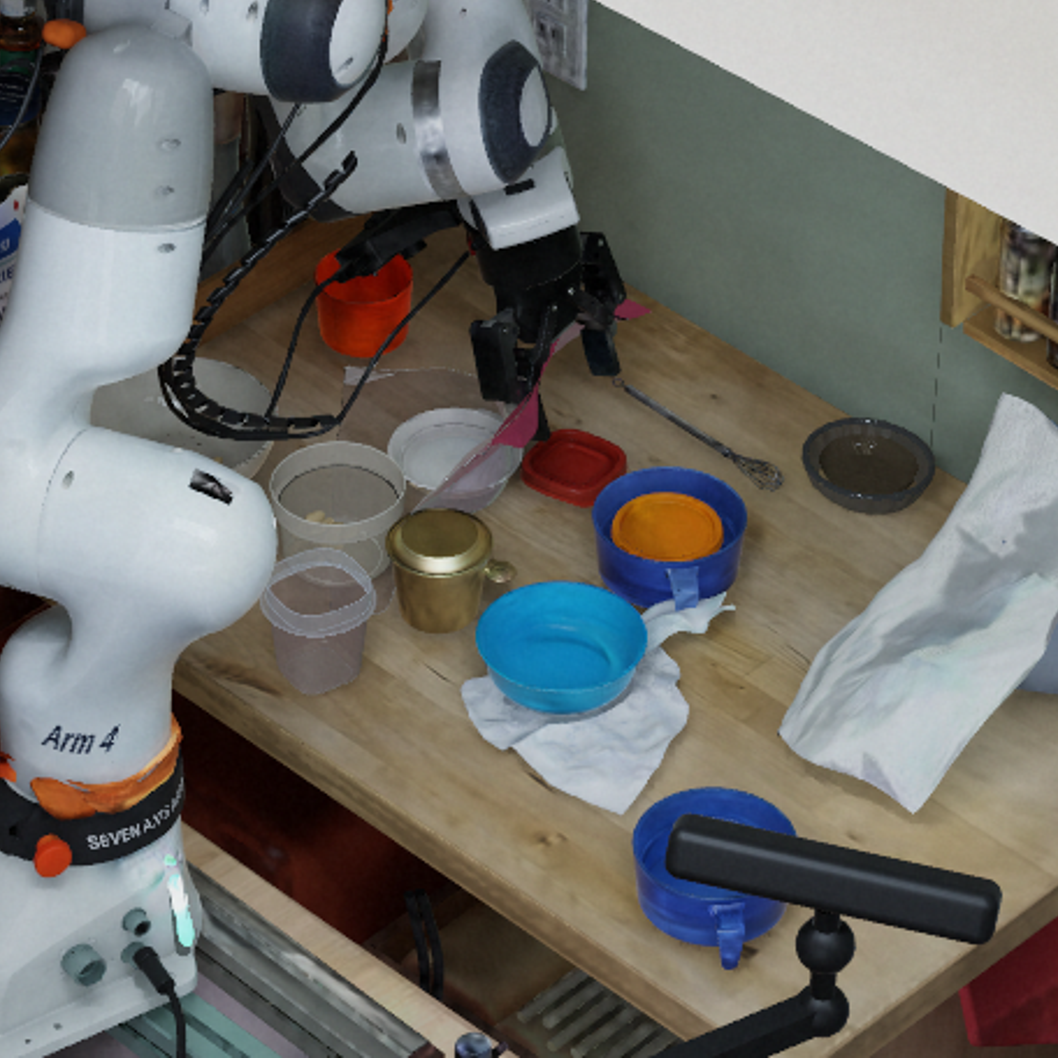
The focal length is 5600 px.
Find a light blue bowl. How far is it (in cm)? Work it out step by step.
Location: (537, 655)
Edge pixels: (478, 647), (646, 647)
Apparent size = 646 − 478 = 168 px
Actual size ≈ 11.4 cm
Distance = focal length × actual size ÷ apparent size = 5600 × 11.4 ÷ 168 = 380.0 cm
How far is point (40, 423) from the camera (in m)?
3.36
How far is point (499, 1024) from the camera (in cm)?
403.5
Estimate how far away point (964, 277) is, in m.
3.80
